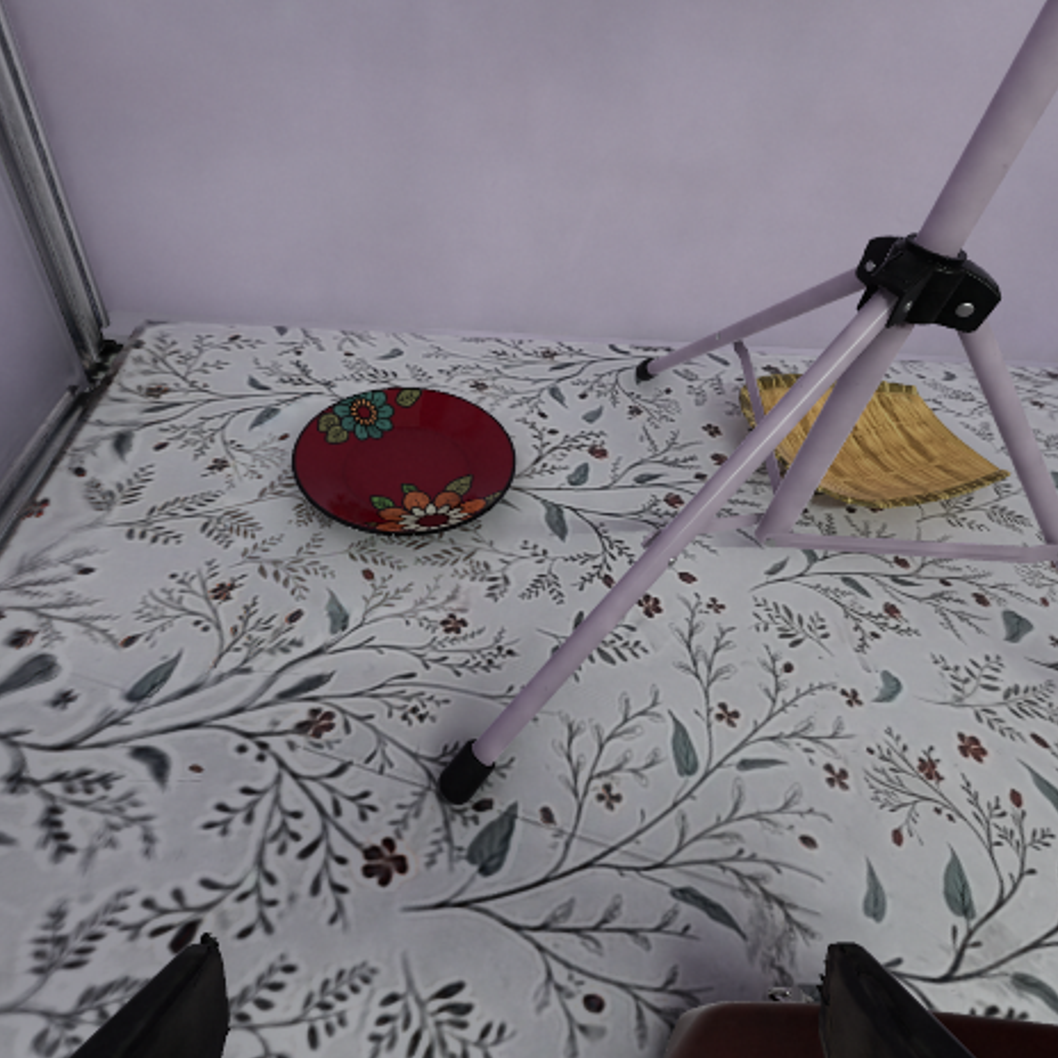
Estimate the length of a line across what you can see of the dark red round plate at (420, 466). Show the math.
Real size ≈ 15.6 cm
Opposite edges: (291, 462), (517, 462)
Apparent size = 517 − 291 = 226 px
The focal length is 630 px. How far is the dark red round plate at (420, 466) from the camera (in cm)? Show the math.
Depth = focal length × real size ÷ apparent size = 630 × 15.6 ÷ 226 = 43.5 cm
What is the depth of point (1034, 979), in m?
0.28
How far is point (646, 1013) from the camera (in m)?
0.26
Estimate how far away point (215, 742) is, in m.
0.31
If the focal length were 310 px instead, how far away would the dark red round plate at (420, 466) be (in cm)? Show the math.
Depth = focal length × real size ÷ apparent size = 310 × 15.6 ÷ 226 = 21.4 cm
